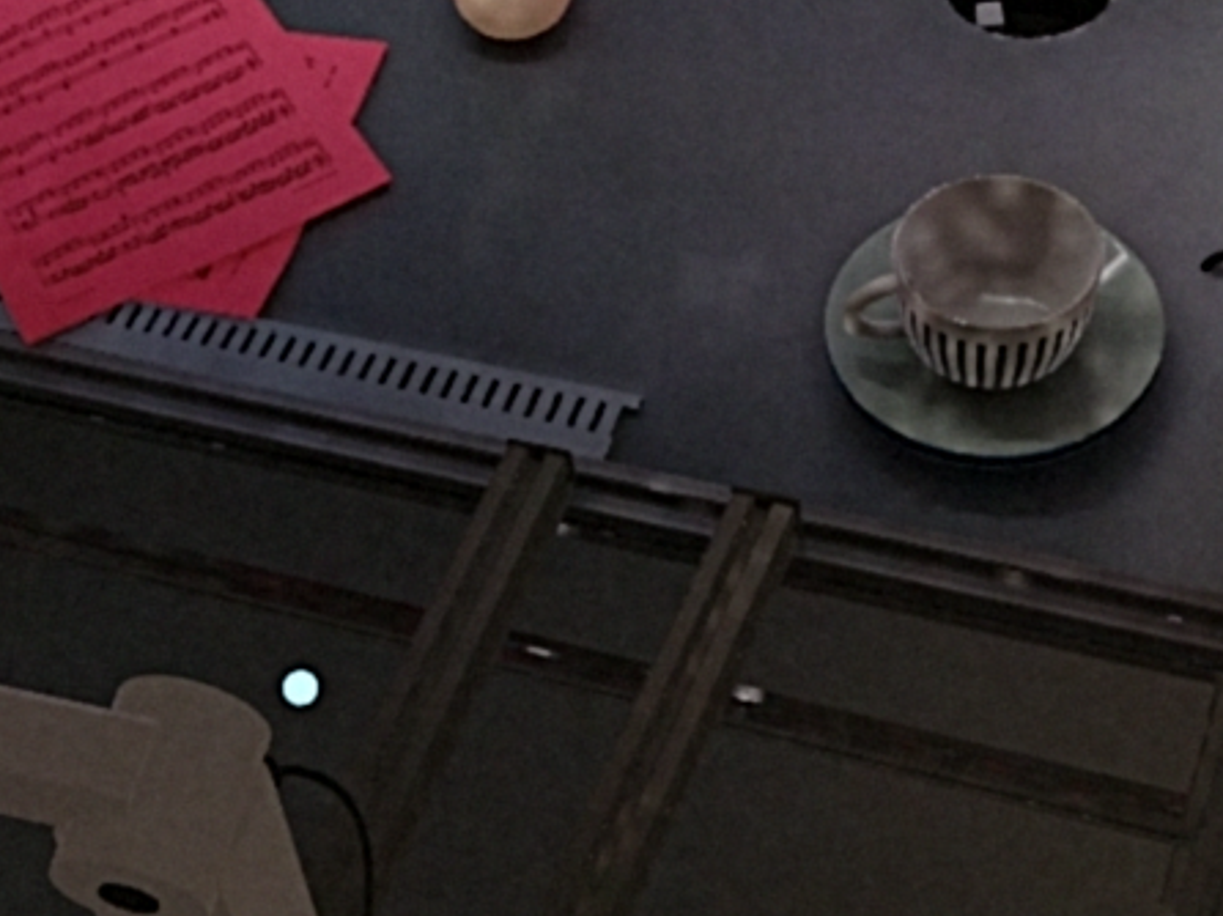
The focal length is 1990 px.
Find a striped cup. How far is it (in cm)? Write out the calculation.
Position in the image: (966, 297)
Opposite edges: (893, 233), (1088, 322)
Size in pixels = sqrt((1088 - 893)^2 + (322 - 233)^2) = 214 px
Physical size ≈ 9.6 cm
Distance = focal length * physical size / size in pixels = 1990 * 9.6 / 214 = 89.3 cm
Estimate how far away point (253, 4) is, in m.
1.167
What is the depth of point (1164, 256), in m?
0.984
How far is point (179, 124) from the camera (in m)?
1.115
